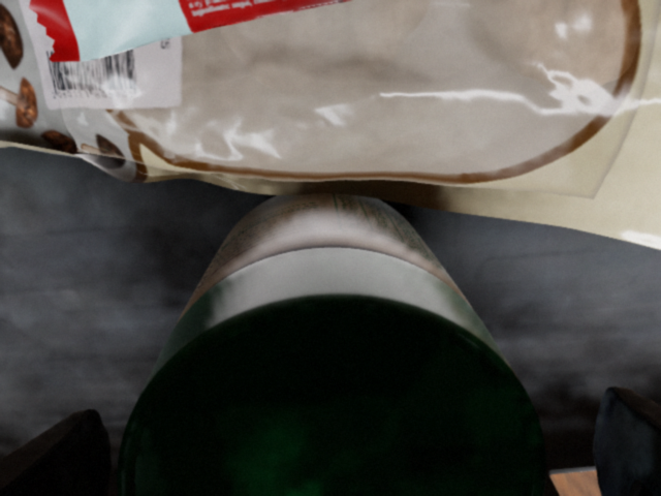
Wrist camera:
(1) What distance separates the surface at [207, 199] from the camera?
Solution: 15.5 centimetres.
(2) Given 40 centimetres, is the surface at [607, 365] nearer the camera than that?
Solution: Yes.
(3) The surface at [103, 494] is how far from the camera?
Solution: 9.5 centimetres.
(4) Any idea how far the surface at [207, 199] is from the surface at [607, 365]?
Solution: 13.8 centimetres.
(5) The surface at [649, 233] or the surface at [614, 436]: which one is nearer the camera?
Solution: The surface at [614, 436].
